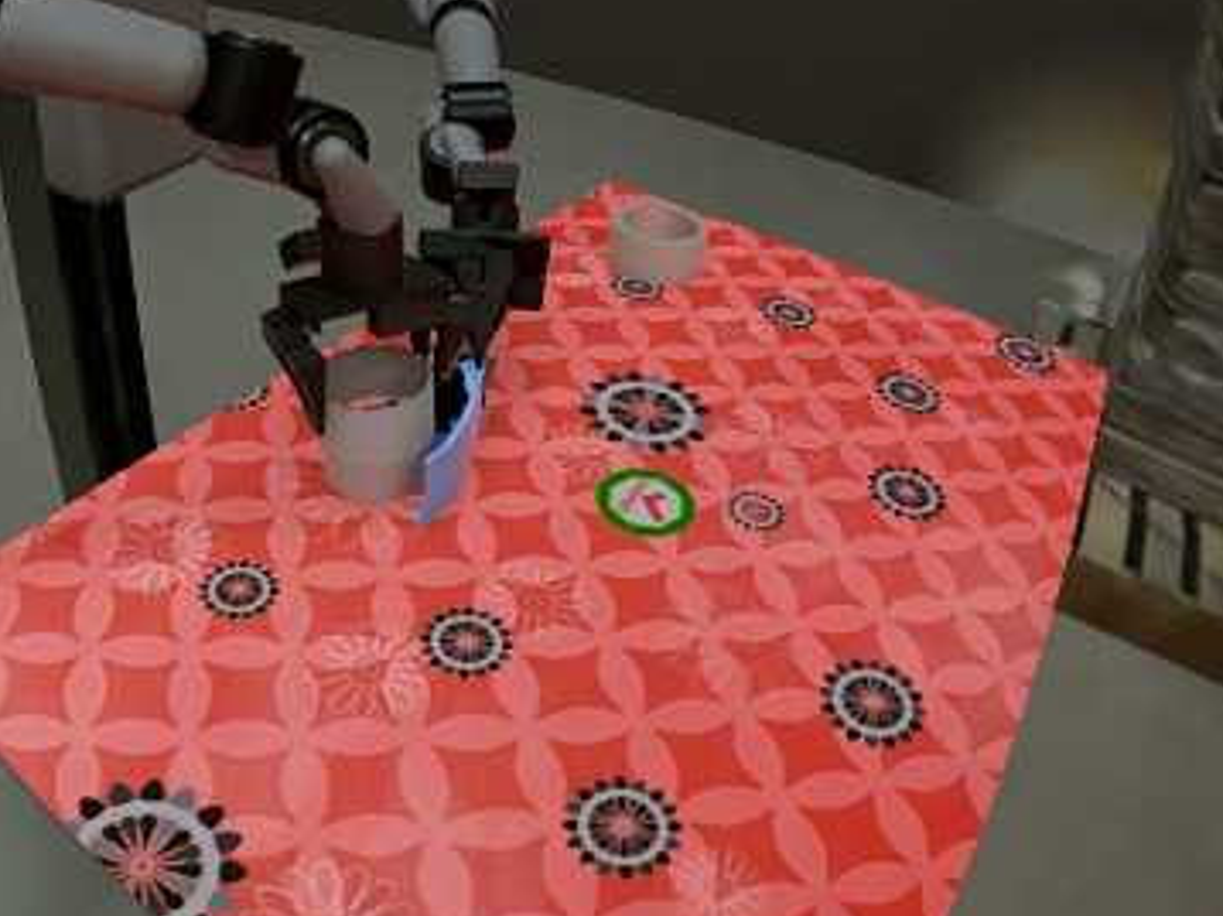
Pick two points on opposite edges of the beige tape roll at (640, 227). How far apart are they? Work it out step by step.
True span ≈ 10.0 cm
Endpoints: (608, 242), (707, 242)
Span in pixels = 707 - 608 = 99 px
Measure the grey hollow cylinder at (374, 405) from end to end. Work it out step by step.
True span ≈ 7.3 cm
Endpoints: (325, 405), (433, 405)
Span in pixels = 433 - 325 = 108 px
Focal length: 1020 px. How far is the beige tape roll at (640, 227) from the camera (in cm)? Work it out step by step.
Distance = focal length × true span / span in pixels = 1020 × 10.0 / 99 = 103.0 cm
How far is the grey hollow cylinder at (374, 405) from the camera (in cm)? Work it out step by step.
Distance = focal length × true span / span in pixels = 1020 × 7.3 / 108 = 68.9 cm
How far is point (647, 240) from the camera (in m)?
0.987
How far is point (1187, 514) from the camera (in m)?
1.688
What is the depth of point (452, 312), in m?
0.679
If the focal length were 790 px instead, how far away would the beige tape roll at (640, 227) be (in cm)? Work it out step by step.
Distance = focal length × true span / span in pixels = 790 × 10.0 / 99 = 79.8 cm
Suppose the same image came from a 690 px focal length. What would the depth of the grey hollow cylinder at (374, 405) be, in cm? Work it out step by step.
Distance = focal length × true span / span in pixels = 690 × 7.3 / 108 = 46.6 cm
